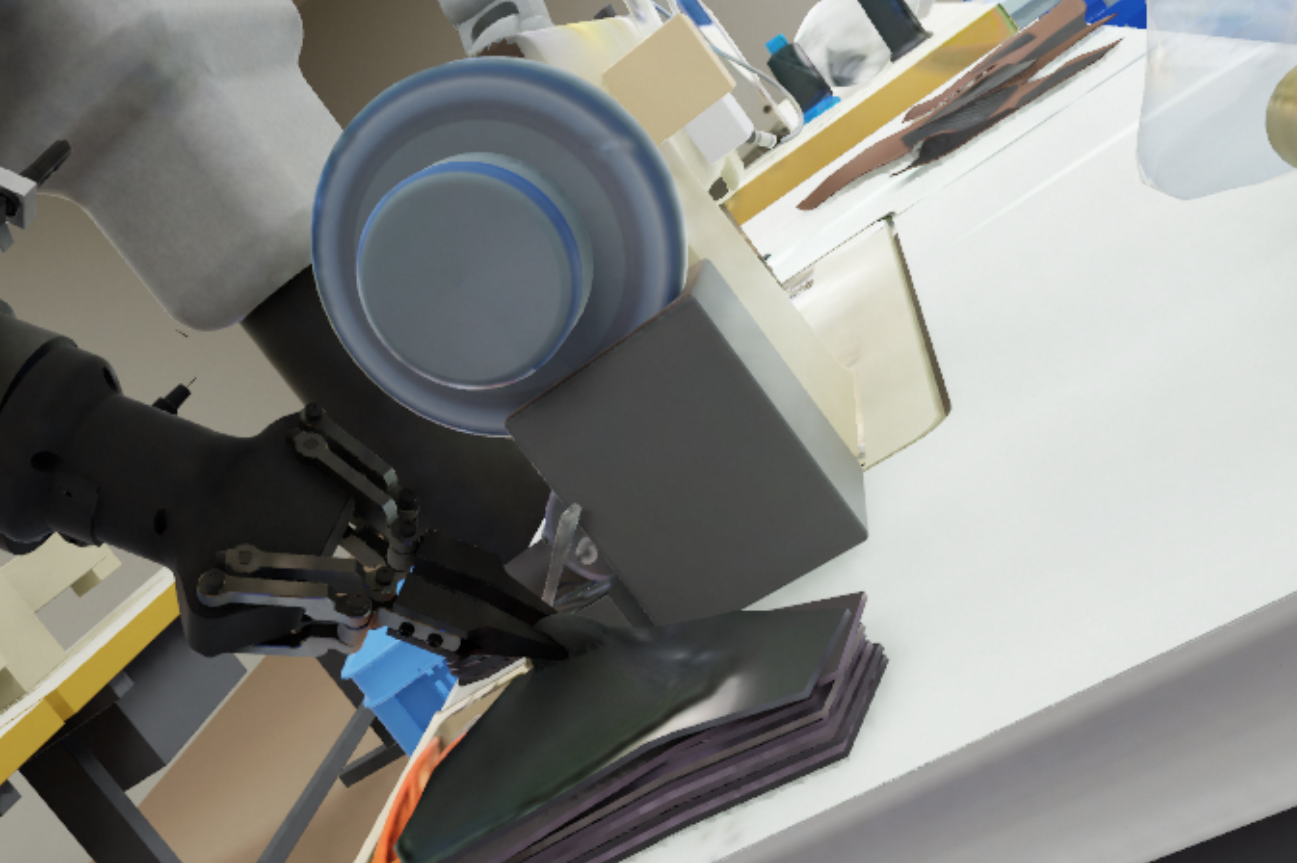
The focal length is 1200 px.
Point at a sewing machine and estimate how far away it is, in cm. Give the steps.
Pixel: (559, 170)
Opposite edges: (410, 75), (863, 541)
Size in pixels = sqrt((863 - 410)^2 + (541 - 75)^2) = 650 px
Actual size: about 22.3 cm
Distance from the camera = focal length * actual size / size in pixels = 1200 * 22.3 / 650 = 41.2 cm
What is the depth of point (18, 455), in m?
0.381
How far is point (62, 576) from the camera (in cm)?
253.4
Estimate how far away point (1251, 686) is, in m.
0.262
